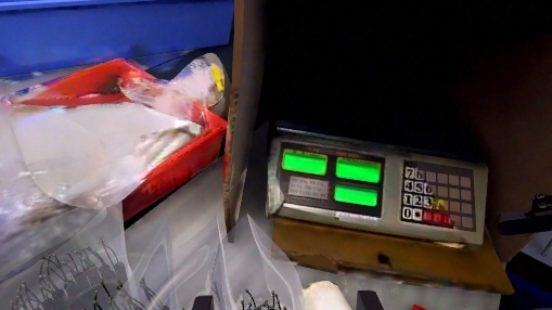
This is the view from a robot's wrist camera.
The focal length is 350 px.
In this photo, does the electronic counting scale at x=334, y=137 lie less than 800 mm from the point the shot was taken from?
Yes.
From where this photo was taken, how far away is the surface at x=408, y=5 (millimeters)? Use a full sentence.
From where the picture was taken, the surface at x=408, y=5 is about 687 mm away.
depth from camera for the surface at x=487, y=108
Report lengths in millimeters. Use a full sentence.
The range from the camera to the surface at x=487, y=108 is 630 mm.
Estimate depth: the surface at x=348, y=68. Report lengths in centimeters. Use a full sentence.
From the viewpoint of this photo, the surface at x=348, y=68 is 77.6 cm away.
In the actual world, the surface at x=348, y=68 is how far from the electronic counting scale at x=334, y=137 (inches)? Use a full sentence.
A straight line from the surface at x=348, y=68 to the electronic counting scale at x=334, y=137 would be 12.0 in long.
